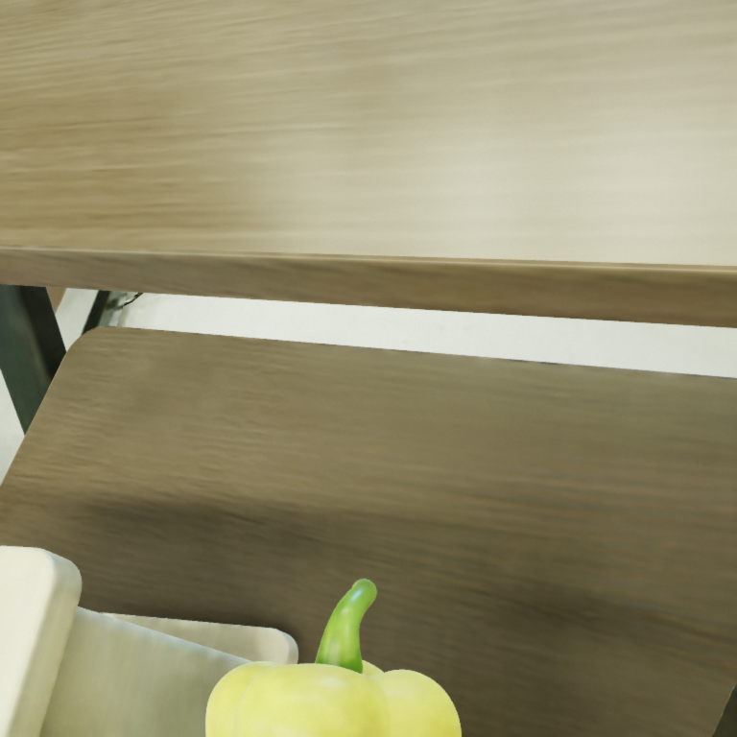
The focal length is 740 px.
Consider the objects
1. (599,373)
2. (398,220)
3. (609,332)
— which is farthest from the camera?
(609,332)

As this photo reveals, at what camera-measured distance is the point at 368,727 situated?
0.129 metres

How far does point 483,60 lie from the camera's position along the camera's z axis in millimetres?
148

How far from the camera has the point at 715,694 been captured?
19.3 centimetres

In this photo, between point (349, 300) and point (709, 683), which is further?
point (709, 683)

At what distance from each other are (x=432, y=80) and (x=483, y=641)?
0.156m

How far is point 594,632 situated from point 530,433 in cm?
6.5

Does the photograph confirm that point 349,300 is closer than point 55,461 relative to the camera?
Yes

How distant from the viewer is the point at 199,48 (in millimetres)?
183

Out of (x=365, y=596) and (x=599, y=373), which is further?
(x=599, y=373)

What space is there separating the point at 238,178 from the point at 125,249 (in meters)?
0.028

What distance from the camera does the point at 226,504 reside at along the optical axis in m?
0.268

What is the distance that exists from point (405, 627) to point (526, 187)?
149 millimetres

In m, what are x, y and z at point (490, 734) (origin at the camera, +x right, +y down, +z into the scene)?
(0.034, 0.101, 0.205)

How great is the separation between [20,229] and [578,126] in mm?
123

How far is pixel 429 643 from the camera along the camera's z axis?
22.2cm

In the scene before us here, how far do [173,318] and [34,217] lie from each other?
3.832 ft

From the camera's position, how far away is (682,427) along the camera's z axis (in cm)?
22.9

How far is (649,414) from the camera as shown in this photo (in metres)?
0.235

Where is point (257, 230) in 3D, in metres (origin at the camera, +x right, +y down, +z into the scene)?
(-0.022, -0.027, 0.144)

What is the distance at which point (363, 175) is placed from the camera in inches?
5.61

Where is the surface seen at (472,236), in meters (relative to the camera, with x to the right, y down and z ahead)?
(0.018, -0.023, 0.126)

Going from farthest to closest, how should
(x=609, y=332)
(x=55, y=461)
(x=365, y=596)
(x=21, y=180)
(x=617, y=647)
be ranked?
(x=609, y=332) > (x=55, y=461) > (x=617, y=647) > (x=21, y=180) > (x=365, y=596)
